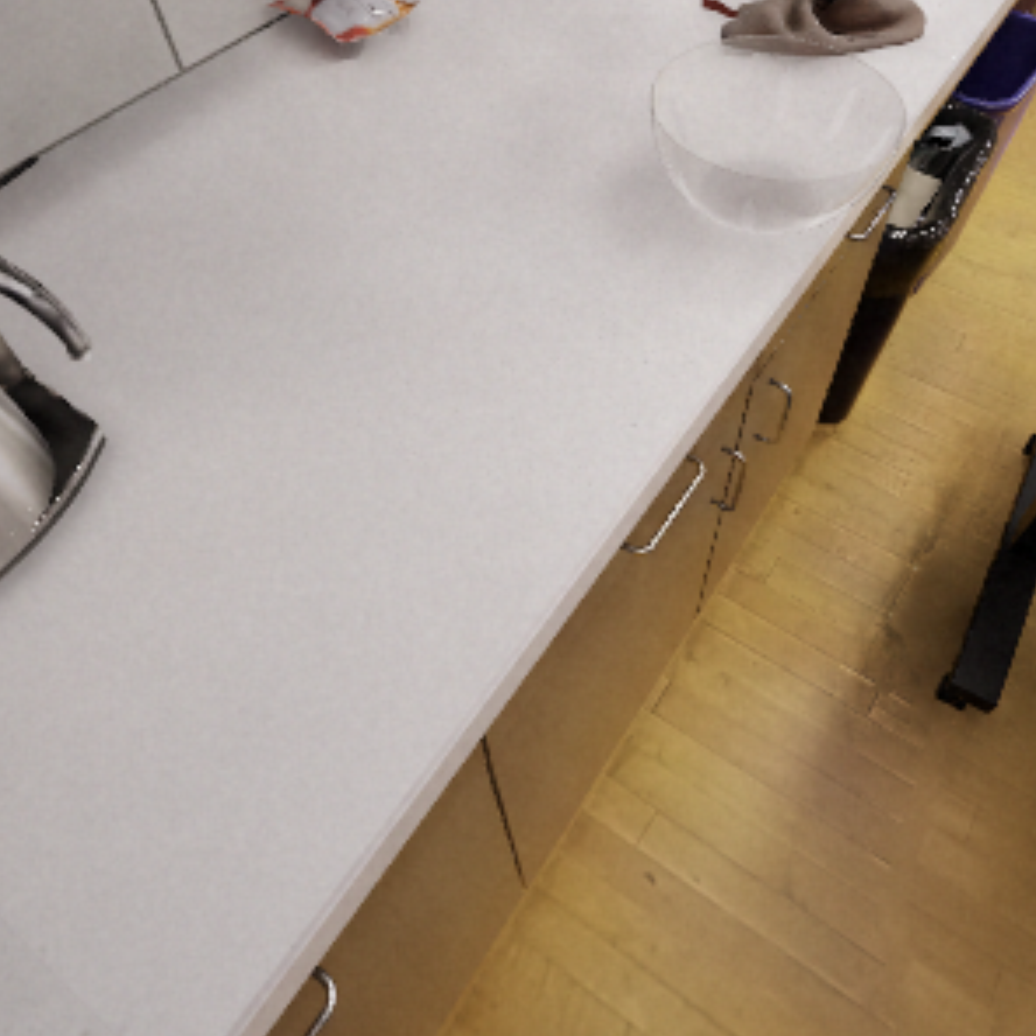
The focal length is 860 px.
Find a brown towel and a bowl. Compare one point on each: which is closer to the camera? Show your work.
Brown towel: pixel (876, 22), depth ≈ 89.1 cm
Bowl: pixel (754, 131), depth ≈ 77.2 cm
Comparison: 77.2 < 89.1
Answer: bowl
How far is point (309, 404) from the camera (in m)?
0.596
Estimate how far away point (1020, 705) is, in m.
1.345
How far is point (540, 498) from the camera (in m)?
0.551
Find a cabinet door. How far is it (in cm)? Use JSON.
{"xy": [568, 705], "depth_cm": 80.6}
